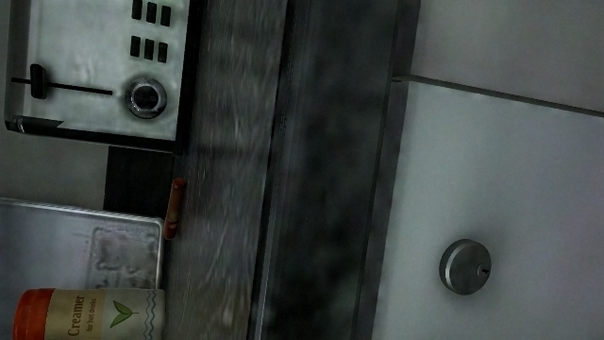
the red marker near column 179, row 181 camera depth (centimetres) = 46
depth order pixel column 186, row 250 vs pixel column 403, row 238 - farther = pixel column 186, row 250
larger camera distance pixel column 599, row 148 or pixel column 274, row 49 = pixel column 599, row 148
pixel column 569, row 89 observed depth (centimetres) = 20
